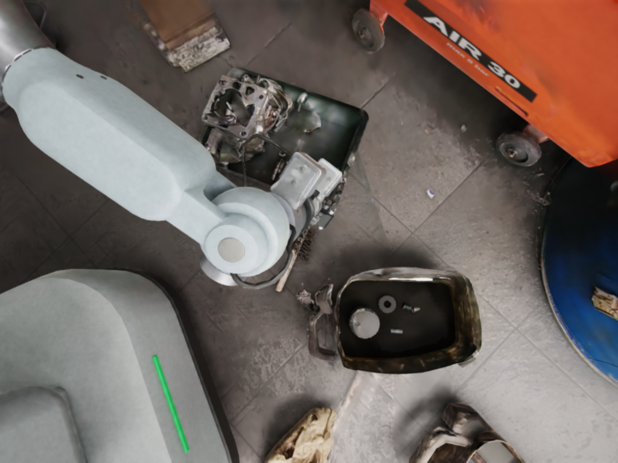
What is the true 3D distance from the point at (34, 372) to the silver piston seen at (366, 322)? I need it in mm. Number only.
573
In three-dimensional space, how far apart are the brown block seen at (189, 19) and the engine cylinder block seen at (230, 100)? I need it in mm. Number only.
233
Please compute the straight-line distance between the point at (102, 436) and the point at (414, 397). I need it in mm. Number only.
583
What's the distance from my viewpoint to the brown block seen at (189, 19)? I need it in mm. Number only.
743
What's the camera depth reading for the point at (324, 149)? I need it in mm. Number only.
795
